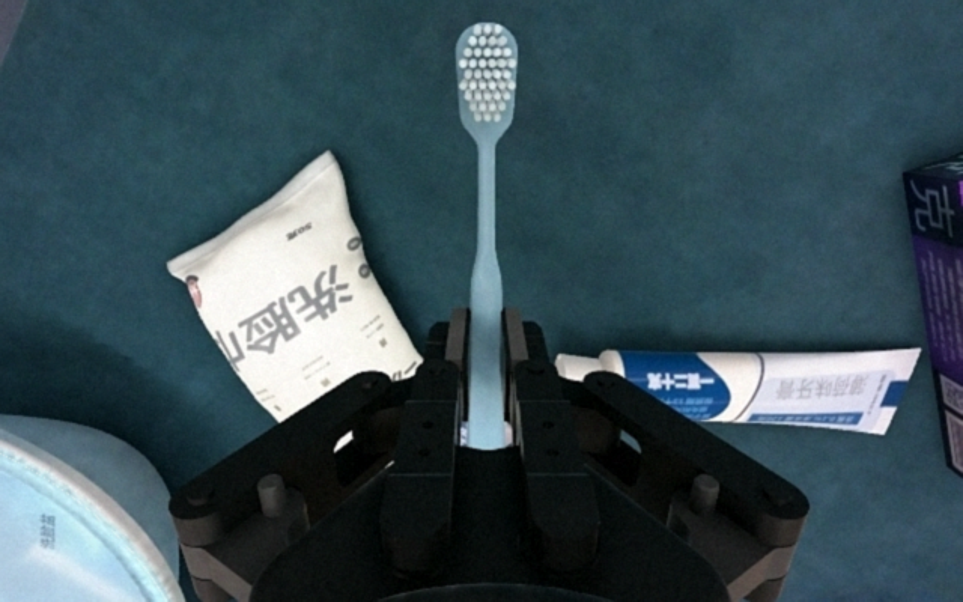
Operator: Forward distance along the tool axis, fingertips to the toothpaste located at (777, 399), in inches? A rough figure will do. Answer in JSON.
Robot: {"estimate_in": 3}
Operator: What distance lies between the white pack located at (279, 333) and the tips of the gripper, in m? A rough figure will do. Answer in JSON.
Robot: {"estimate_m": 0.14}
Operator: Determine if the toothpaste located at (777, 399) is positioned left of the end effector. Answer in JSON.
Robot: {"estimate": false}
